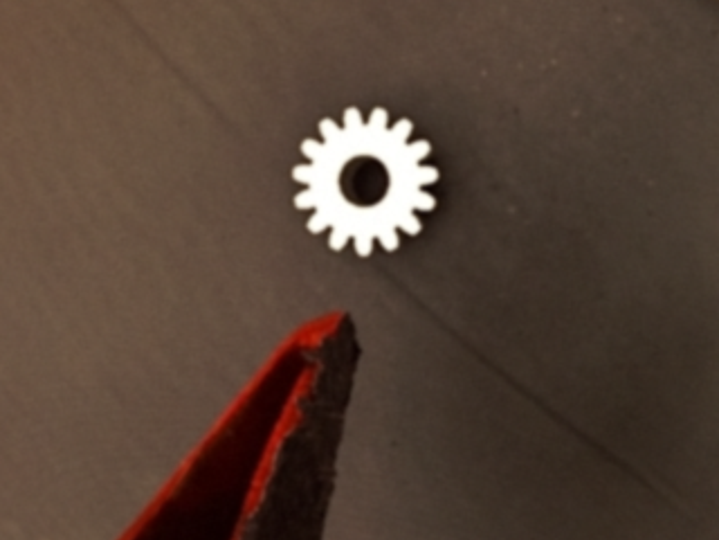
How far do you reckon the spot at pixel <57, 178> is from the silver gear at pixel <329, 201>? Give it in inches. 4.6 in
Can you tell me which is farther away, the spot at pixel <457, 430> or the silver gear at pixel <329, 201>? the spot at pixel <457, 430>
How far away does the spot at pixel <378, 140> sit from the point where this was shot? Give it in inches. 6.8 in
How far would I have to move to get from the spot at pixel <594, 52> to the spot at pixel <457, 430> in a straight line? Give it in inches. 5.4 in
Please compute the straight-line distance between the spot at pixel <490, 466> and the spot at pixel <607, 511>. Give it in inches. 1.9 in
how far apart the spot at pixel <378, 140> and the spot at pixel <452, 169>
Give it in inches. 1.3 in
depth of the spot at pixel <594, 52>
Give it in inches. 7.3 in
